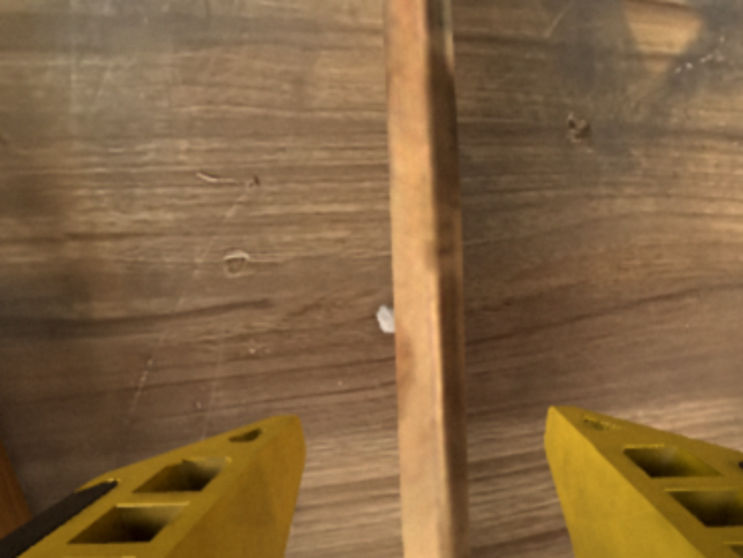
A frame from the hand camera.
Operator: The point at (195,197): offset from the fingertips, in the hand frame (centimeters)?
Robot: left: 12.4 / up: 2.6 / forward: 14.1
